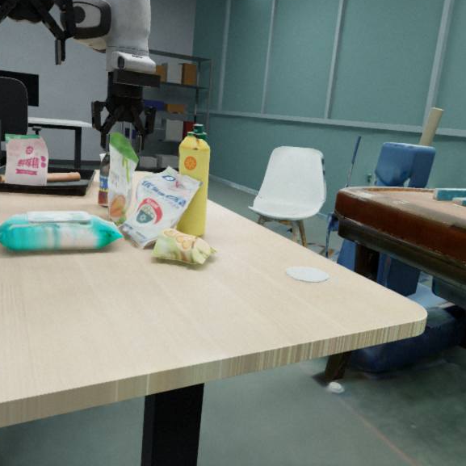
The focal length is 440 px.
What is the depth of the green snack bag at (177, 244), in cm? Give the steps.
Real size ≈ 11.1 cm
Edge pixels: (156, 241), (217, 252)
Size in pixels = √((217 - 156)² + (252 - 241)²) = 62 px
Depth = focal length × real size / size in pixels = 440 × 11.1 / 62 = 78.8 cm
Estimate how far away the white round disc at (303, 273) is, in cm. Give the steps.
Real size ≈ 7.5 cm
Edge pixels: (285, 271), (328, 276)
Size in pixels = √((328 - 285)² + (276 - 271)²) = 43 px
Depth = focal length × real size / size in pixels = 440 × 7.5 / 43 = 76.7 cm
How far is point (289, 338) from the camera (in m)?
0.537
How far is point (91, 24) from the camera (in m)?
0.881
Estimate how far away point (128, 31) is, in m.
0.893
